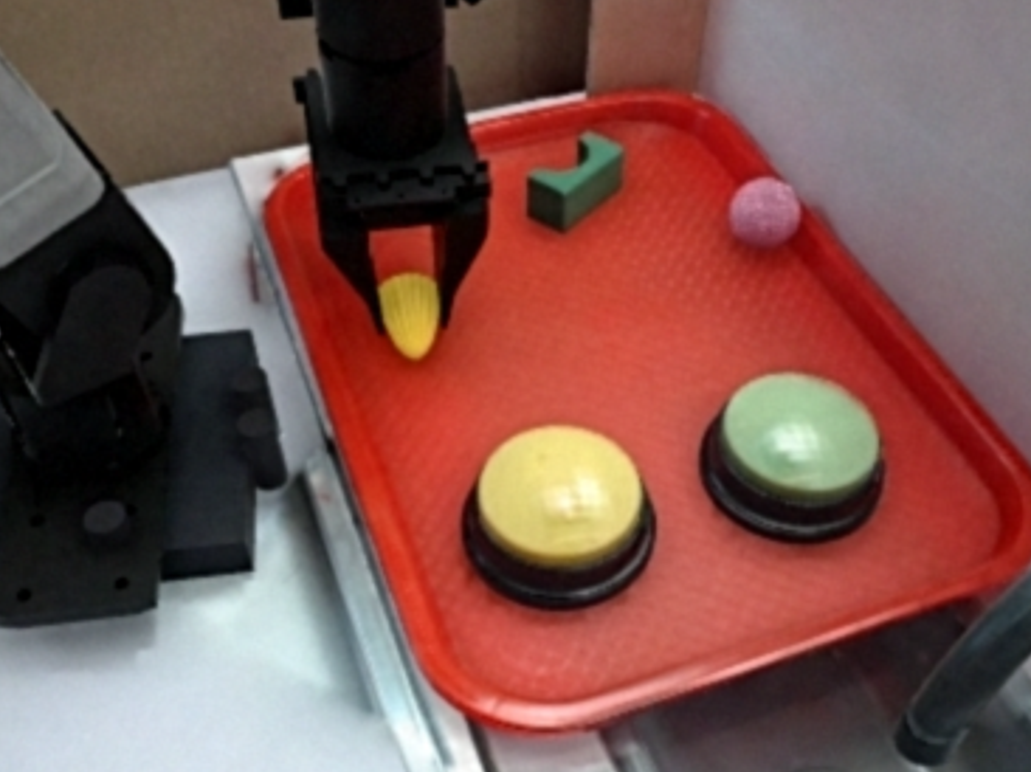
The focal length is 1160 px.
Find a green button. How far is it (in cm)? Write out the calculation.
Position in the image: (764, 443)
Endpoints: (699, 459), (884, 459)
Span in the image = 884 - 699 = 185 px
True span ≈ 8.6 cm
Depth = focal length * true span / span in the image = 1160 * 8.6 / 185 = 53.9 cm
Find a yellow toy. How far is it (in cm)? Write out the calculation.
Position in the image: (398, 302)
Endpoints: (405, 273), (418, 357)
Span in the image = sqrt((418 - 405)^2 + (357 - 273)^2) = 85 px
True span ≈ 4.5 cm
Depth = focal length * true span / span in the image = 1160 * 4.5 / 85 = 61.4 cm
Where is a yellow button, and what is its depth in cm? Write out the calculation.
Position in the image: (576, 508)
Endpoints: (459, 518), (655, 518)
Span in the image = 655 - 459 = 196 px
True span ≈ 8.9 cm
Depth = focal length * true span / span in the image = 1160 * 8.9 / 196 = 52.7 cm
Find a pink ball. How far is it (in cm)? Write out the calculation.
Position in the image: (759, 201)
Endpoints: (764, 178), (764, 250)
Span in the image = 250 - 178 = 72 px
True span ≈ 4.1 cm
Depth = focal length * true span / span in the image = 1160 * 4.1 / 72 = 66.1 cm
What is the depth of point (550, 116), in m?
0.743
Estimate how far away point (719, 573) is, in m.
0.525
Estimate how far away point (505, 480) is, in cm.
51.1
